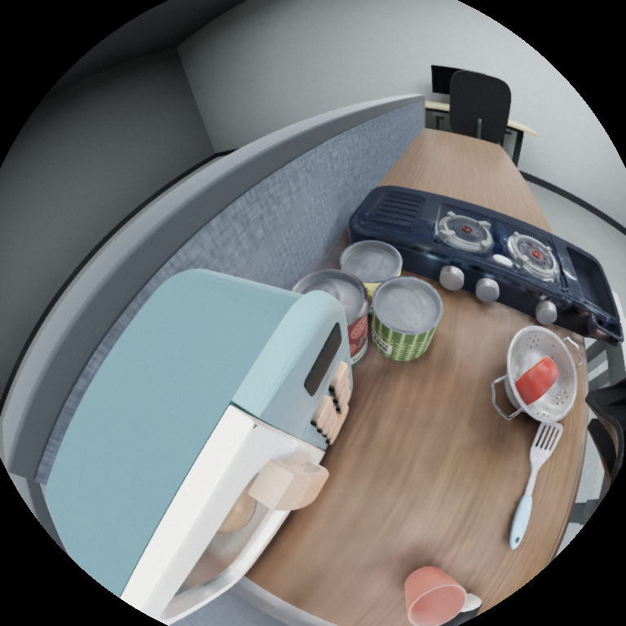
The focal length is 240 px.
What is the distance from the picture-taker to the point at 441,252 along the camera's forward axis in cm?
23.5

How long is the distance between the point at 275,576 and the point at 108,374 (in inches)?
8.36

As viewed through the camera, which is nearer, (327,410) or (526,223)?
(327,410)

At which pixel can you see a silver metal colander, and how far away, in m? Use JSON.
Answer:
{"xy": [517, 343], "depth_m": 0.172}

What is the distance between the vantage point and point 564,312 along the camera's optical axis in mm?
170

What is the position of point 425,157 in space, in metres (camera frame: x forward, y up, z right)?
(0.524, 0.443, 0.322)

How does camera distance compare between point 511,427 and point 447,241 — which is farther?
point 447,241

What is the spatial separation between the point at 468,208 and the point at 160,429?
1.334 ft

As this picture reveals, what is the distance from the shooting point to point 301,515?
149 millimetres

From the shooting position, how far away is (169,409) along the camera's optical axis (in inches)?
2.64

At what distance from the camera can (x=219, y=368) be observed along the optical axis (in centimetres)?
7.4

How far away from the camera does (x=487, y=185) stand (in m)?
0.40

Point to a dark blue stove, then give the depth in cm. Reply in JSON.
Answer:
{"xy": [442, 222], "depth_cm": 26.2}

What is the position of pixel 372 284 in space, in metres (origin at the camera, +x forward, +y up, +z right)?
(0.217, 0.027, 0.055)

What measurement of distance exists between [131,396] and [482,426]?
10.06 inches

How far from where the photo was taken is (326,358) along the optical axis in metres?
0.10

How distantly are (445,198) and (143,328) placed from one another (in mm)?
398

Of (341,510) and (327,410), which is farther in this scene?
(341,510)

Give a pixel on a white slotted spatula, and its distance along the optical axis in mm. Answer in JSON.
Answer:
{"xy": [535, 451], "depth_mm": 124}

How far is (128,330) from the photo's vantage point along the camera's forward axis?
0.10 m
